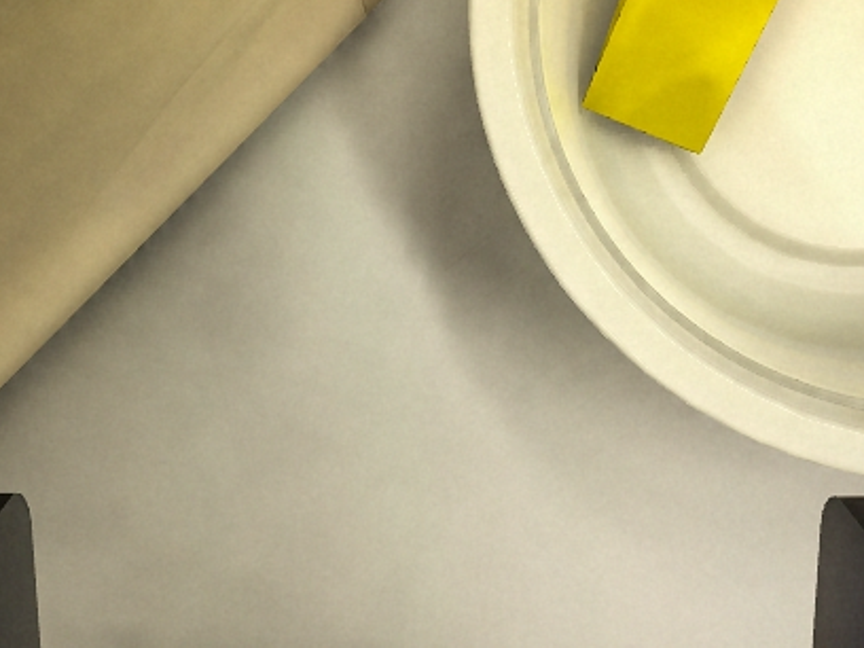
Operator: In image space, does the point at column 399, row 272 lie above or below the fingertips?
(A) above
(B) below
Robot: A
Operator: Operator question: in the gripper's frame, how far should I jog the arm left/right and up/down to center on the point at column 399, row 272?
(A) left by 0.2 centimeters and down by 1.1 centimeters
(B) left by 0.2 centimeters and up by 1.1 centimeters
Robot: A
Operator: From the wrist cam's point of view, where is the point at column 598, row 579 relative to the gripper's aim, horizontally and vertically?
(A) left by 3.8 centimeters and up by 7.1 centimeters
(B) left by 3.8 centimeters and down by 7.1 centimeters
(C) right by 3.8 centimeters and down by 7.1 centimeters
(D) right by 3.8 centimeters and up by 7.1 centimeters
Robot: C
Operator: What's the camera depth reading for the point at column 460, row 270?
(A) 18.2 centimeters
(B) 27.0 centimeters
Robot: B
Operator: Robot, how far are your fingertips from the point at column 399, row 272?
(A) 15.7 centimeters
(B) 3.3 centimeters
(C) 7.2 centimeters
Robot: A
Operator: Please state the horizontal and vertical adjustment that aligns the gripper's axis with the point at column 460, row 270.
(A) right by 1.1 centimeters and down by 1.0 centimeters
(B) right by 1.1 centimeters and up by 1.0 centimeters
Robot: A
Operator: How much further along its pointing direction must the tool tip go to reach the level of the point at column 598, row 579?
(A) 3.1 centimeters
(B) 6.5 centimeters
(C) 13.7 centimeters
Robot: C
